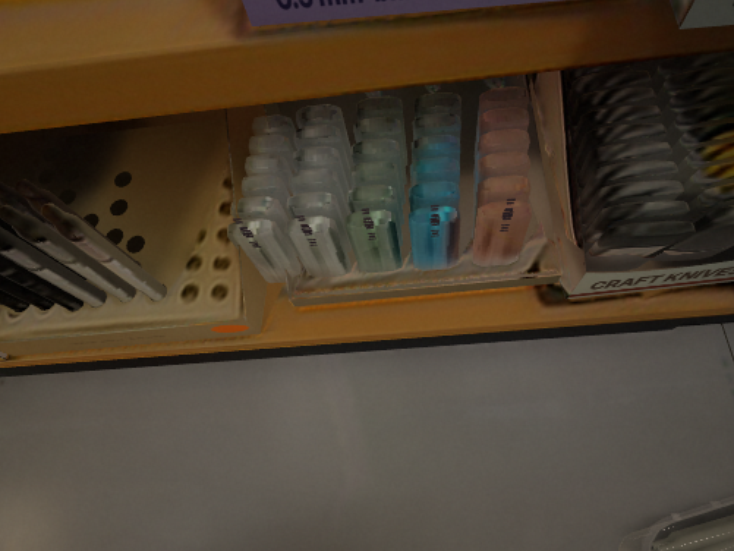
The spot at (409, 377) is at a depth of 418 millimetres.
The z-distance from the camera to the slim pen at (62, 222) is 216 millimetres.
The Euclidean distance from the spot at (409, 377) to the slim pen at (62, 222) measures 274 millimetres.
